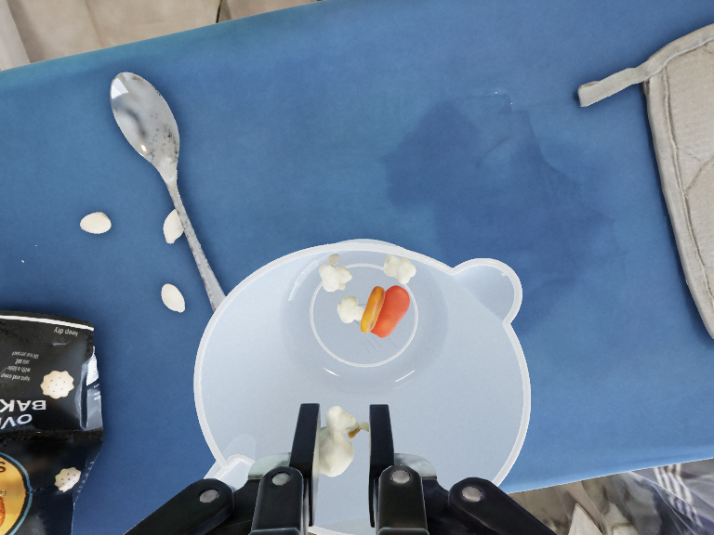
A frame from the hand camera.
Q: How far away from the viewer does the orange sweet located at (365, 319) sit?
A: The orange sweet located at (365, 319) sits about 27.9 centimetres away.
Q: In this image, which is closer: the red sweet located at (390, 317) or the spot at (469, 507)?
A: Closer: the spot at (469, 507)
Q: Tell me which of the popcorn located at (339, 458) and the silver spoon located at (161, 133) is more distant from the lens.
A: The silver spoon is further.
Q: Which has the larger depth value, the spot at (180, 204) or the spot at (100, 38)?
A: The farther one is the spot at (100, 38).
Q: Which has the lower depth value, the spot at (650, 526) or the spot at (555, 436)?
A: It's the spot at (555, 436).
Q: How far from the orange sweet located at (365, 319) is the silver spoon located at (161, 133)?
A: About 16.9 centimetres, straight-line.
